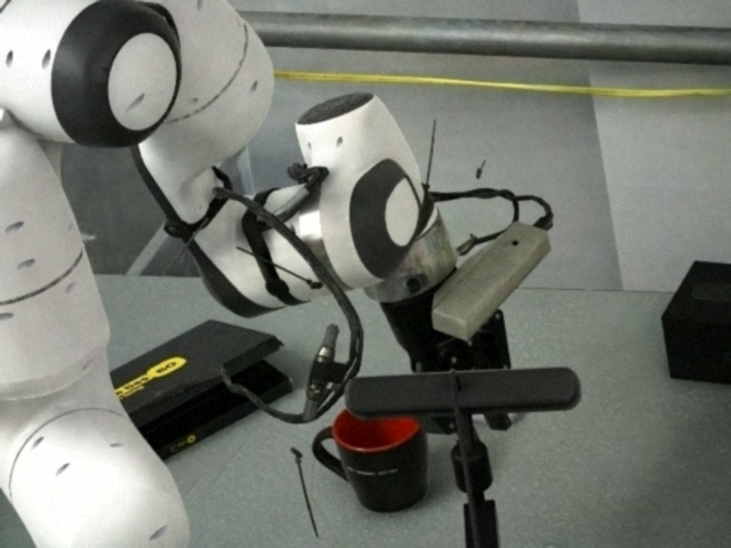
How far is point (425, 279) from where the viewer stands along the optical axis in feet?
7.534

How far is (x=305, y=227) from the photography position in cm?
218.9

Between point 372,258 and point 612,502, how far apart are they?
1.542ft

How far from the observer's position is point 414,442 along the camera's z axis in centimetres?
253.5

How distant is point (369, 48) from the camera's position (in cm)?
306.7

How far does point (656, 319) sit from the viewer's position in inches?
109.01

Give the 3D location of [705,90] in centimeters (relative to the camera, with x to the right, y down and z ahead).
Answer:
(37.4, -20.2, 295.9)

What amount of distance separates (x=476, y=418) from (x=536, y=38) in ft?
1.655

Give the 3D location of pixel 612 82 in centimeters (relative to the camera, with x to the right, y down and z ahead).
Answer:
(28.1, -21.8, 305.6)

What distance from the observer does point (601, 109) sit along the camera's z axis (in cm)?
308.3

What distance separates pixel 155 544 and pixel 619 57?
116.6cm

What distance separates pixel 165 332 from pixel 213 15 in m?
0.982

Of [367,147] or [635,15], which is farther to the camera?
[635,15]

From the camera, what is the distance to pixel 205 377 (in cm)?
214.1

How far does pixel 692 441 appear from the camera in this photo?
2.583m

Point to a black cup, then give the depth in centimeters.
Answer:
(398, 485), 254.9 centimeters

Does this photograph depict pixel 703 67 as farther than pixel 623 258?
No

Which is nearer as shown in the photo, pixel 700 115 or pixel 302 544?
pixel 302 544
